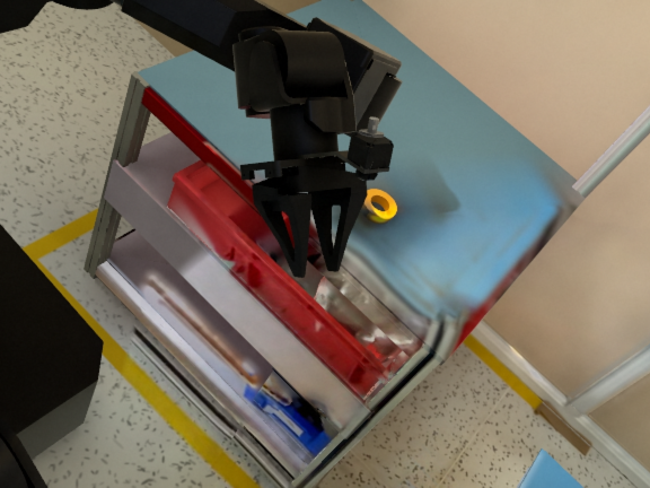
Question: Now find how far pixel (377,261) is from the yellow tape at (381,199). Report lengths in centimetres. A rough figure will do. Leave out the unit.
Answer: 15

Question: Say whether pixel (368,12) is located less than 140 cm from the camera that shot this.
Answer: no

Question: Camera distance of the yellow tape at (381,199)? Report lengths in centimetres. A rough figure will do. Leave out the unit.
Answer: 144

